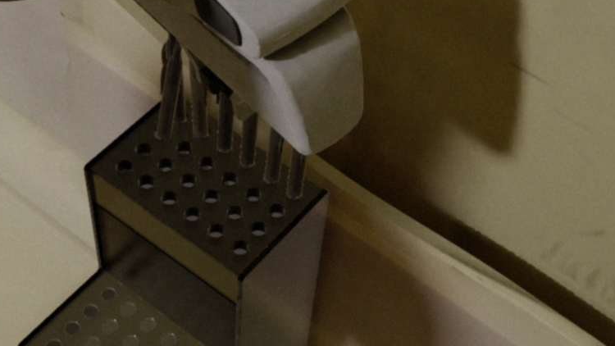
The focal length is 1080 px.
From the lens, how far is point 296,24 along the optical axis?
48.7cm

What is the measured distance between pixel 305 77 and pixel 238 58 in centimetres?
5.3

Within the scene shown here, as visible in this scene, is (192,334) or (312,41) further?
(192,334)

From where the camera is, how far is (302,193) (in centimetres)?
73.5

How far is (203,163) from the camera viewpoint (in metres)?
0.751

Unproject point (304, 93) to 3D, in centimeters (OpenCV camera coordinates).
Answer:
(-0.1, -3.8, 51.2)

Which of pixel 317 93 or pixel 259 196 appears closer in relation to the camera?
pixel 317 93

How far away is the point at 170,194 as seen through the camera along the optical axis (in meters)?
0.729

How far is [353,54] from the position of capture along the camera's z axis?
521 mm

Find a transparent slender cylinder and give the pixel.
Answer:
(293,191)

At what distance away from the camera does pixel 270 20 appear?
1.577 ft

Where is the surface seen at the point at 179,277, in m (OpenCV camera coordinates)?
(-0.089, 0.073, 0.751)

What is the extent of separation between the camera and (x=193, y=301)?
76.3 cm

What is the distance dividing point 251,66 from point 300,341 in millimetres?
390

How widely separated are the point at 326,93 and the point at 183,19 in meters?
0.103

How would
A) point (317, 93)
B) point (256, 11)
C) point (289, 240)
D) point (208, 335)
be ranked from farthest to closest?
point (208, 335)
point (289, 240)
point (317, 93)
point (256, 11)

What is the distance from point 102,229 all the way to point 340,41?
334 millimetres

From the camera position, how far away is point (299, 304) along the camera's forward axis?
82.2 centimetres
